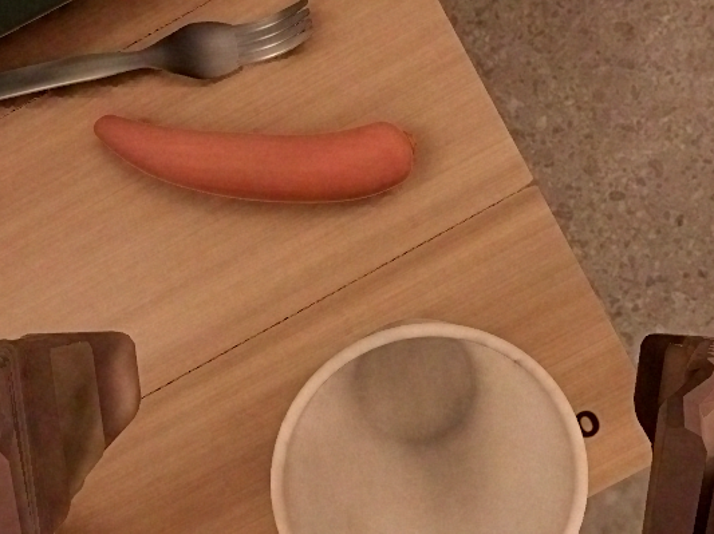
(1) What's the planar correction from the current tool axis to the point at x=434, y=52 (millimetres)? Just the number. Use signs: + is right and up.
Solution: [25, 92]
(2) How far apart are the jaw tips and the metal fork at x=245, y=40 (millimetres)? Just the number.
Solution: 188
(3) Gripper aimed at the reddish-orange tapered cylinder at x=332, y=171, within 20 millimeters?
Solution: No.
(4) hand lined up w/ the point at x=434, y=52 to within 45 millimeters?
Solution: No.
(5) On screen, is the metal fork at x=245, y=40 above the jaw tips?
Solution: Yes.
